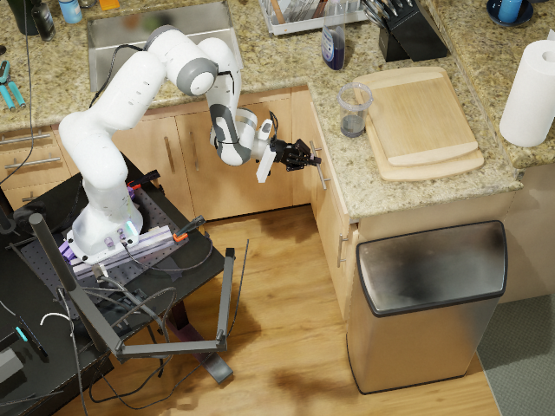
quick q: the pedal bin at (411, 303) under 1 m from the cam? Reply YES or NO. NO
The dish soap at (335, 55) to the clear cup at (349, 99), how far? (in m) 0.22
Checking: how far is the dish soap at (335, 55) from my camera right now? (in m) 2.33
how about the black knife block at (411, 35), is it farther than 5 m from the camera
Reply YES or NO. NO
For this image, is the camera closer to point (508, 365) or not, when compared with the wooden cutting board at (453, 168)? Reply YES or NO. NO
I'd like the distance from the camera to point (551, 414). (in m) 2.55
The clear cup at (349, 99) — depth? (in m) 2.18
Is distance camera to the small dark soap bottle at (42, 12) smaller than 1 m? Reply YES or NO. NO
